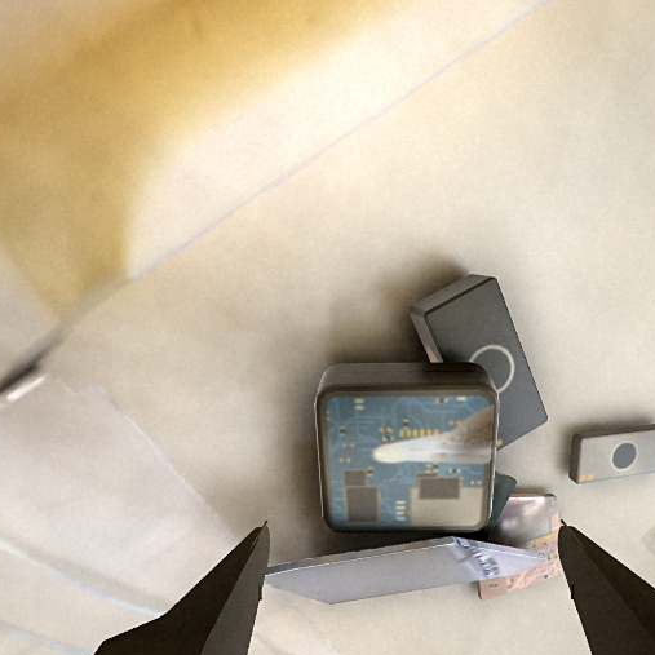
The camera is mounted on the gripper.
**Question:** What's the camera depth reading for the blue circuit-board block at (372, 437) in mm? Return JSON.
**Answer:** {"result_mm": 109}

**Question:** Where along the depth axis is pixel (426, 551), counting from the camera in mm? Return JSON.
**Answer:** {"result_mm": 111}

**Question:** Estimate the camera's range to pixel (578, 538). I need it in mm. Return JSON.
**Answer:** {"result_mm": 81}

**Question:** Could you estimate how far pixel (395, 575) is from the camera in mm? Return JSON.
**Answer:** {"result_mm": 122}

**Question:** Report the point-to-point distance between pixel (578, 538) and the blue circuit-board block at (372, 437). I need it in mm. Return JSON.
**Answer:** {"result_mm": 45}

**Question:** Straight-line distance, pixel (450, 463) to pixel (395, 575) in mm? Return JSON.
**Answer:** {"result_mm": 36}

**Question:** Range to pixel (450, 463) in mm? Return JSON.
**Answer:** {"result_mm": 109}

